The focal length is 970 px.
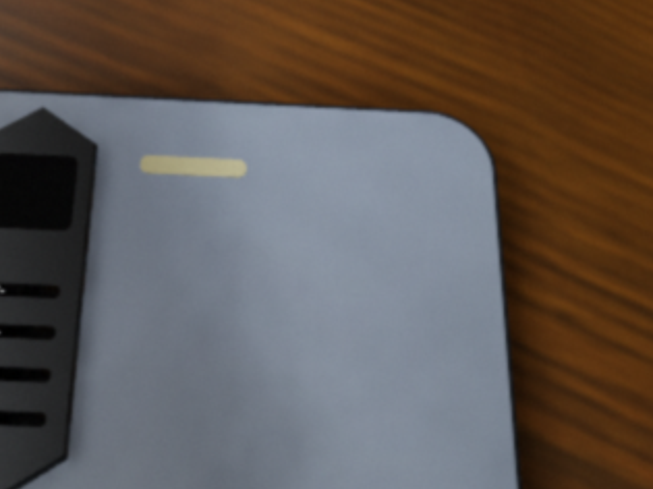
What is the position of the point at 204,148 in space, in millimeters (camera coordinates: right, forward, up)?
(-15, 120, 12)

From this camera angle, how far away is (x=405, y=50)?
0.14 metres

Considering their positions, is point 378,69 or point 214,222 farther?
point 378,69

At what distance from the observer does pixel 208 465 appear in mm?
102

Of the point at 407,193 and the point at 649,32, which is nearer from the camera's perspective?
the point at 407,193

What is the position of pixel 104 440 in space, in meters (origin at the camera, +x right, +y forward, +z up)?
(-0.024, 0.102, -0.021)

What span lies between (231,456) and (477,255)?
0.04 metres

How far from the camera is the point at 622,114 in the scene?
0.456 ft

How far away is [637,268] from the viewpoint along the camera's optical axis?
12.8 centimetres

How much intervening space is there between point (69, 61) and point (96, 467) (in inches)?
2.33

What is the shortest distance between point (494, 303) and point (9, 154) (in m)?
0.06

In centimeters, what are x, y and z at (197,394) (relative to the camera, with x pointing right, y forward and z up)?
(-1.4, 10.6, -1.7)

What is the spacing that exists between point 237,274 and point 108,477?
0.091ft

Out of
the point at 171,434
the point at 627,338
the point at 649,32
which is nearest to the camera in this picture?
the point at 171,434

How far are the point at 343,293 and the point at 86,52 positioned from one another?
0.05 metres

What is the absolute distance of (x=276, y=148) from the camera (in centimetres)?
12.1

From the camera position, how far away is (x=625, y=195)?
0.13m

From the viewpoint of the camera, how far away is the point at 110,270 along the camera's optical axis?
4.37 inches

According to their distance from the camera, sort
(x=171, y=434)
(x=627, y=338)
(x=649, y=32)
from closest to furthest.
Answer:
1. (x=171, y=434)
2. (x=627, y=338)
3. (x=649, y=32)

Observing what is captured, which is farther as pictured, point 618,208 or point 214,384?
point 618,208

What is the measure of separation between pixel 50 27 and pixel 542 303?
0.08 metres

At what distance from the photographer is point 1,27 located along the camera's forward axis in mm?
133

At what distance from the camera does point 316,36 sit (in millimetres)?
139
